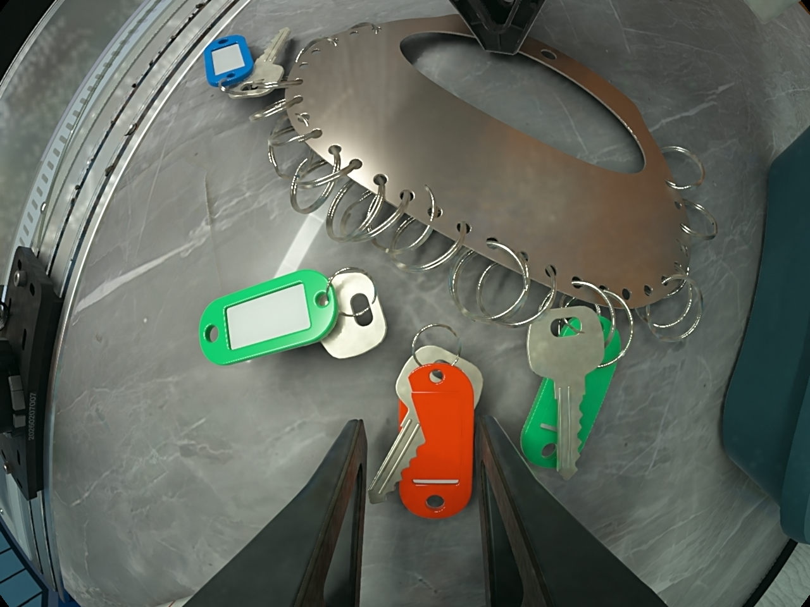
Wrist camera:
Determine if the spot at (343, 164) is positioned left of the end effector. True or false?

True

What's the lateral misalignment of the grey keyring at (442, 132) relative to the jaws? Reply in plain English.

Estimate: 0.6 cm to the right.

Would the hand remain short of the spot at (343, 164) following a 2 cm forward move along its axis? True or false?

True

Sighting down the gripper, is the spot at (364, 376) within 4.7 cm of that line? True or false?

True

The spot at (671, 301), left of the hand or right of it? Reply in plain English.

Right!

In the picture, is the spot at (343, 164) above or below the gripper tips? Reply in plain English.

In the picture, the spot at (343, 164) is above the gripper tips.

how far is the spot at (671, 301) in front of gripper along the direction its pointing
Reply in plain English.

Around 3.1 cm forward.

